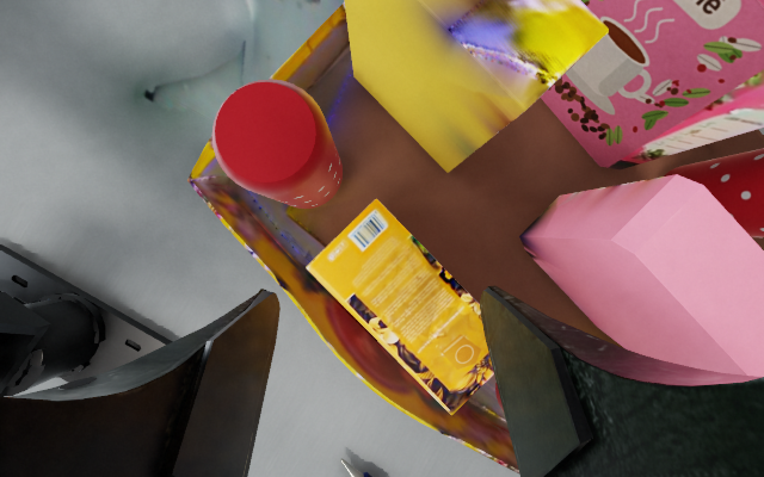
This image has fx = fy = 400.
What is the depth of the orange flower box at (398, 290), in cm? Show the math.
Real size ≈ 13.0 cm
Edges: (340, 232), (487, 381)
Size in the image = √((487 − 340)² + (381 − 232)²) = 209 px
Distance = focal length × real size / size in the image = 400 × 13.0 / 209 = 24.9 cm
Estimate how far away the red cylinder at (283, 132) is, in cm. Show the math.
Real size ≈ 5.6 cm
Edges: (261, 195), (300, 88)
Size in the image = √((300 − 261)² + (195 − 88)²) = 114 px
Distance = focal length × real size / size in the image = 400 × 5.6 / 114 = 19.6 cm
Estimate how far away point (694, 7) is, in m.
0.183
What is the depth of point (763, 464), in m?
0.044
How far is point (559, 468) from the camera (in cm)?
9.4
